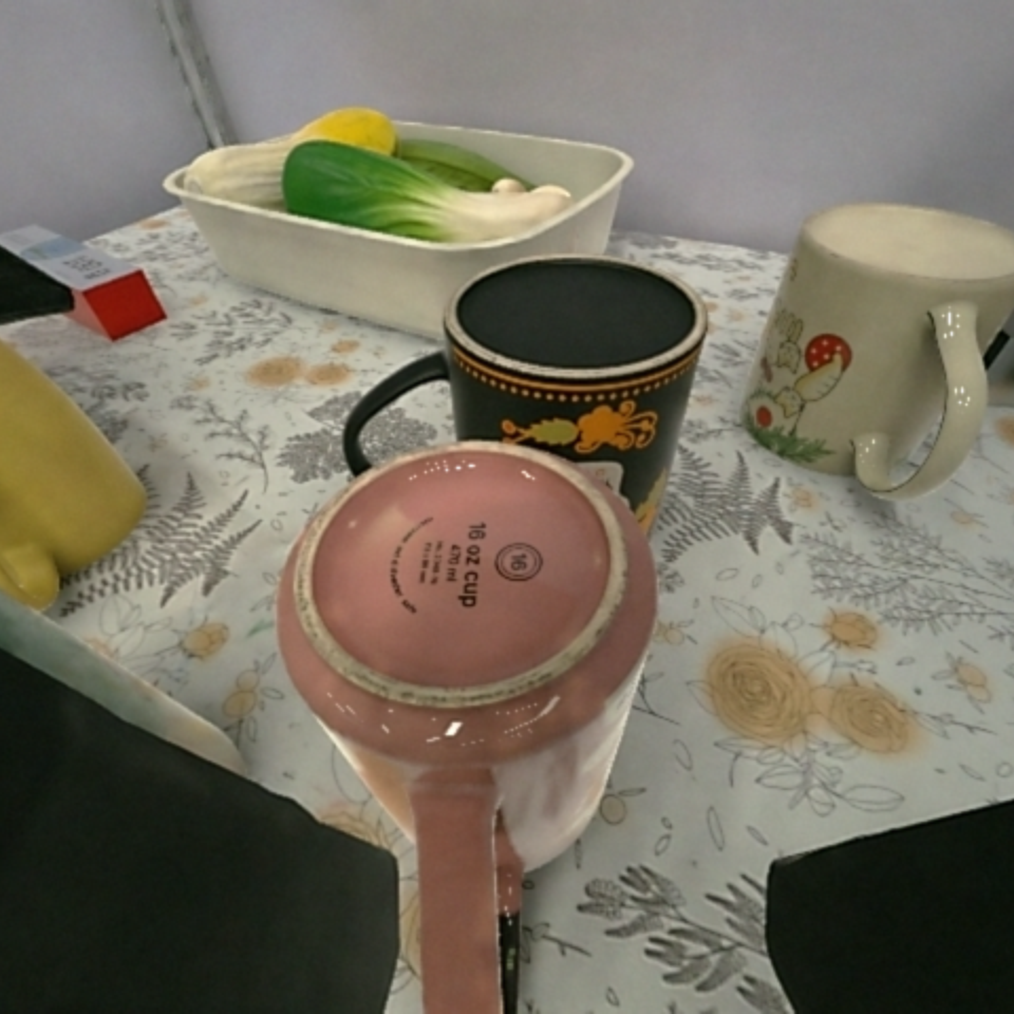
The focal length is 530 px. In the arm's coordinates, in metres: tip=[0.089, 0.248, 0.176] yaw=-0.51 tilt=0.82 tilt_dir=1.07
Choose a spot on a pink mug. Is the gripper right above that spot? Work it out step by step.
Pink mug: at (467, 571)
Spot straight below the gripper: (551, 937)
Offset right in the picture ≈ -0.019 m
Offset up in the picture ≈ 0.056 m
Picture right, in the arm's axes = (cos(yaw), sin(yaw)) = (cos(-0.51), sin(-0.51)) = (0.873, -0.488)
Picture up, in the arm's axes = (-sin(yaw), cos(yaw)) = (0.488, 0.873)
Move = offset right · picture right + offset up · picture up = -0.019 · (0.873, -0.488) + 0.056 · (0.488, 0.873) = (0.011, 0.058) m
Goal = tip + move = (0.089, 0.248) + (0.011, 0.058) = (0.100, 0.306) m
Length of the move = √(0.011² + 0.058²) = 0.059 m
Lined up (within 0.02 m)? 0.059 ≥ 0.02, so no
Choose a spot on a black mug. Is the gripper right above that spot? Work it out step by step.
Black mug: at (512, 372)
Spot straight below the gripper: (551, 937)
Offset right in the picture ≈ -0.010 m
Offset up in the picture ≈ 0.140 m
Picture right, in the arm's axes = (cos(yaw), sin(yaw)) = (cos(-0.51), sin(-0.51)) = (0.873, -0.488)
Picture up, in the arm's axes = (-sin(yaw), cos(yaw)) = (0.488, 0.873)
Move = offset right · picture right + offset up · picture up = -0.010 · (0.873, -0.488) + 0.140 · (0.488, 0.873) = (0.060, 0.127) m
Goal = tip + move = (0.089, 0.248) + (0.060, 0.127) = (0.149, 0.375) m
Length of the move = √(0.060² + 0.127²) = 0.140 m
Lined up (within 0.02 m)? 0.140 ≥ 0.02, so no
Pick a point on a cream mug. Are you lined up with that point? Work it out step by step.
Cream mug: at (833, 398)
Spot straight below the gripper: (551, 937)
Offset right in the picture ≈ 0.153 m
Offset up in the picture ≈ 0.210 m
Picture right, in the arm's axes = (cos(yaw), sin(yaw)) = (cos(-0.51), sin(-0.51)) = (0.873, -0.488)
Picture up, in the arm's axes = (-sin(yaw), cos(yaw)) = (0.488, 0.873)
Move = offset right · picture right + offset up · picture up = 0.153 · (0.873, -0.488) + 0.210 · (0.488, 0.873) = (0.236, 0.109) m
Goal = tip + move = (0.089, 0.248) + (0.236, 0.109) = (0.325, 0.357) m
Length of the move = √(0.236² + 0.109²) = 0.260 m
Lined up (within 0.02 m)? 0.260 ≥ 0.02, so no
